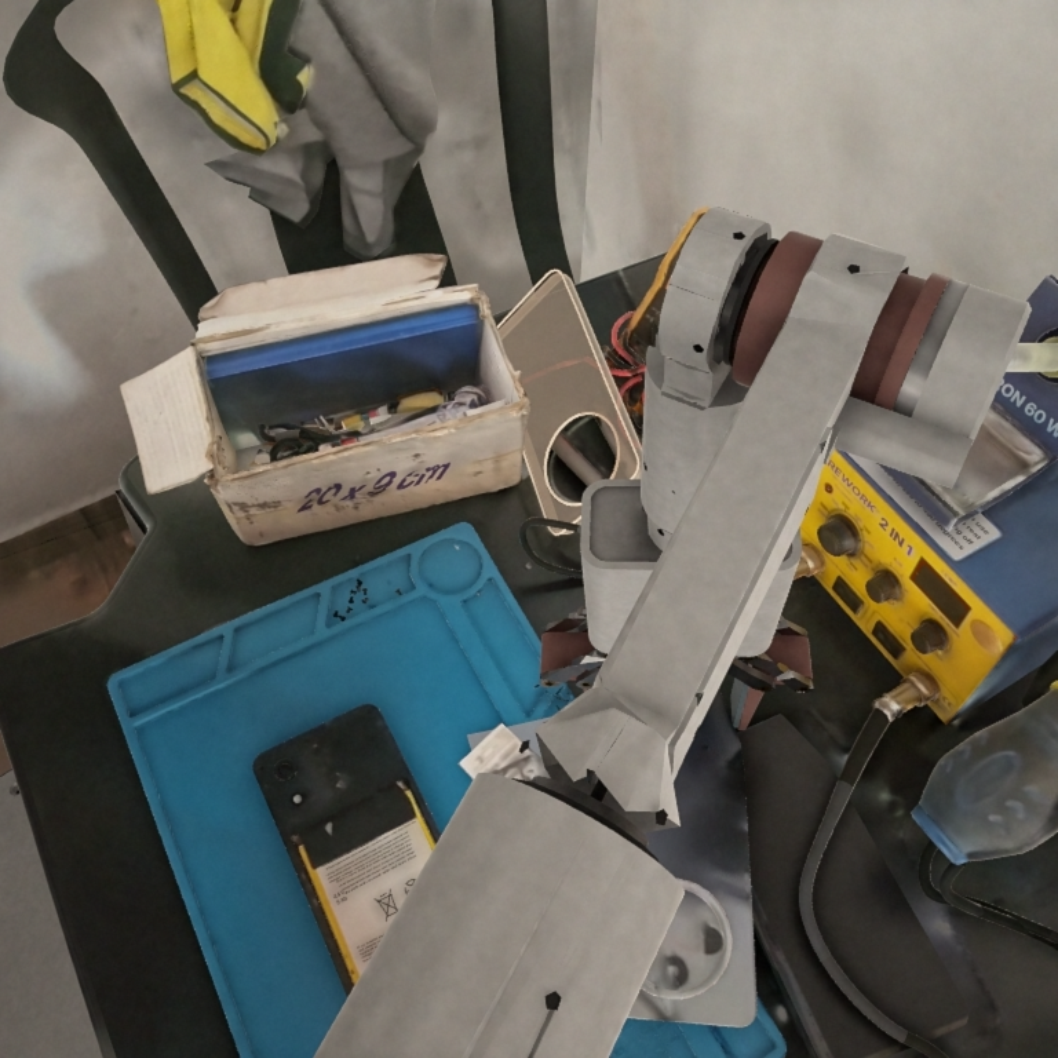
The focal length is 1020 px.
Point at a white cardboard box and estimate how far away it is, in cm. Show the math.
Position in the image: (407, 480)
Endpoints: (135, 441), (508, 355)
Apparent size = sqrt((508 - 135)^2 + (441 - 355)^2) = 383 px
True size: about 23.2 cm
Depth = focal length * true size / apparent size = 1020 * 23.2 / 383 = 61.8 cm
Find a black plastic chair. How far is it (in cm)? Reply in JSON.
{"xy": [51, 99], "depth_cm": 76.7}
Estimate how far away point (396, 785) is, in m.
0.560
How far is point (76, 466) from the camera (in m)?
1.443
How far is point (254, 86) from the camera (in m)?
0.822
